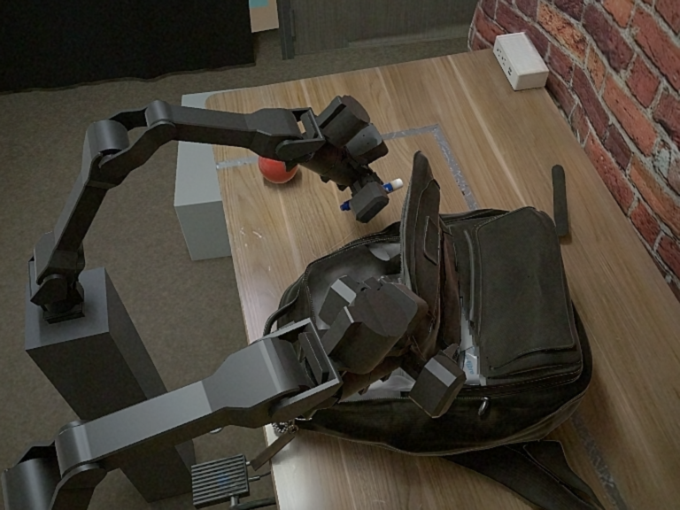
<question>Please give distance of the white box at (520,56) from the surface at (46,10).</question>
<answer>1847 millimetres or so.</answer>
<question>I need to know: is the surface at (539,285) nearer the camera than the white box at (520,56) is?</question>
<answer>Yes</answer>
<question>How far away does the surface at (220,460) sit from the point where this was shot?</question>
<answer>The depth is 1603 millimetres.</answer>
